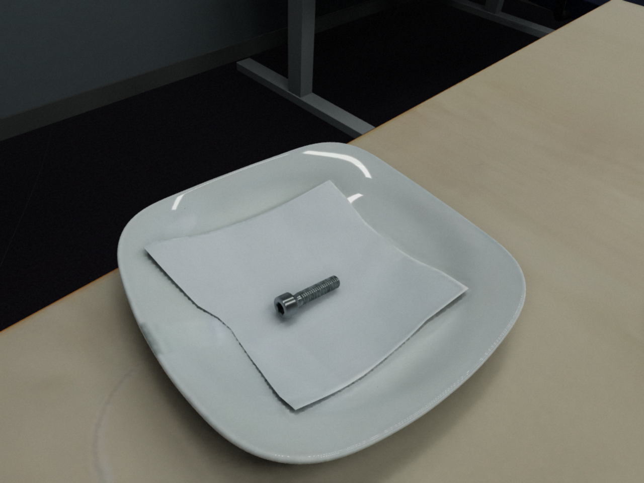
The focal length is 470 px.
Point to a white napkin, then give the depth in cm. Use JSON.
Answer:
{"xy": [232, 260], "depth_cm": 21.2}

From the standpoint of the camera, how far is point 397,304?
20.1cm

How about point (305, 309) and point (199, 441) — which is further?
point (305, 309)

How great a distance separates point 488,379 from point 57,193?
1.439m

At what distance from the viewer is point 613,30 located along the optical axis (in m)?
0.475

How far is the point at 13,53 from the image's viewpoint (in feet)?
4.629

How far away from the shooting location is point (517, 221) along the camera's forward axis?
261 mm

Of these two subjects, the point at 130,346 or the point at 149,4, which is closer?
the point at 130,346

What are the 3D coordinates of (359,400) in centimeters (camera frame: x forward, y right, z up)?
(16.0, 1.3, -5.5)

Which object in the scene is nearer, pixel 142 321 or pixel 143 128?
pixel 142 321

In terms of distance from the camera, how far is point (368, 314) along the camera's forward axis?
7.87 inches

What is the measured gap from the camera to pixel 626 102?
14.44 inches

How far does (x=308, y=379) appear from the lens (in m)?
0.169

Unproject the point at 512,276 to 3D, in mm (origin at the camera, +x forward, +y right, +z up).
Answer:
(190, 78, -14)

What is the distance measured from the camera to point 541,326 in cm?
21.2

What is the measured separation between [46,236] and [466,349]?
4.311ft

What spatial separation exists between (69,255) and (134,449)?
1.173 metres

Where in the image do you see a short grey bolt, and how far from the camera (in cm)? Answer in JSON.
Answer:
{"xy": [286, 305], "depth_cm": 18.9}
